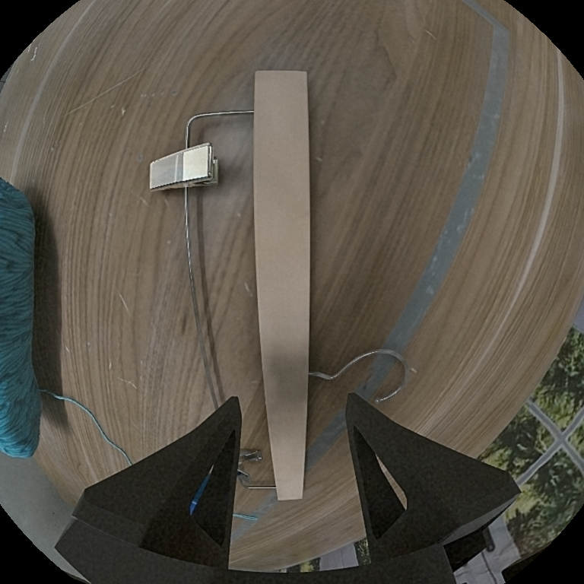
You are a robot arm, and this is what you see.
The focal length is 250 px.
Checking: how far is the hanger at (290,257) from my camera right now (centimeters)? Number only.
12.2
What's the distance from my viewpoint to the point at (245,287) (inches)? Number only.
5.6
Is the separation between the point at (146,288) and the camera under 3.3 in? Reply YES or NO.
NO
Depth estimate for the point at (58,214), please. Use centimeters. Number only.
11.9
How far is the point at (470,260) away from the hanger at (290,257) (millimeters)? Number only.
125
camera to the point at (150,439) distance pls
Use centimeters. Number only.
18.7
